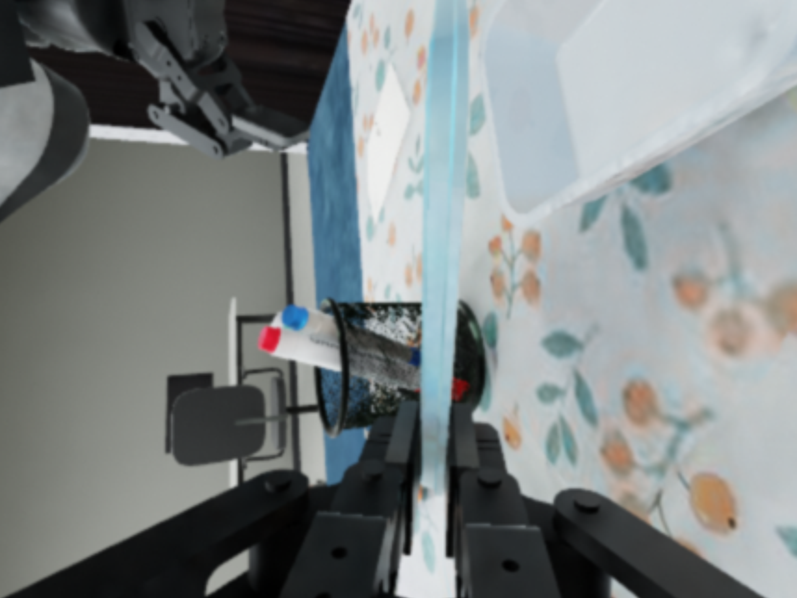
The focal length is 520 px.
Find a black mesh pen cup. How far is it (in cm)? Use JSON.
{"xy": [352, 424], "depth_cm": 32.5}
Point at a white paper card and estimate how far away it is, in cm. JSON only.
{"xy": [389, 143], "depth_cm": 52.3}
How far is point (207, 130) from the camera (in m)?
0.300
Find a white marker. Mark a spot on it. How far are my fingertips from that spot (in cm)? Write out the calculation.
Where the fingertips would meet: pixel (434, 446), depth ≈ 14.5 cm
White marker: pixel (277, 344), depth ≈ 29.1 cm
Ahead = object depth - fingertip depth = 29.1 - 14.5 = 14.6 cm
Right of the fingertips ≈ -8.2 cm
Down from the fingertips ≈ -0.3 cm
Distance = sqrt(ahead^2 + right^2 + down^2) = sqrt(14.6^2 + (-8.2)^2 + (-0.3)^2) = 16.7 cm
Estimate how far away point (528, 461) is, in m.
0.297
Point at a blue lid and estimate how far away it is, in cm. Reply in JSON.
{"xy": [444, 54], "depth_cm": 9.1}
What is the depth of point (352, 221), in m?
0.671
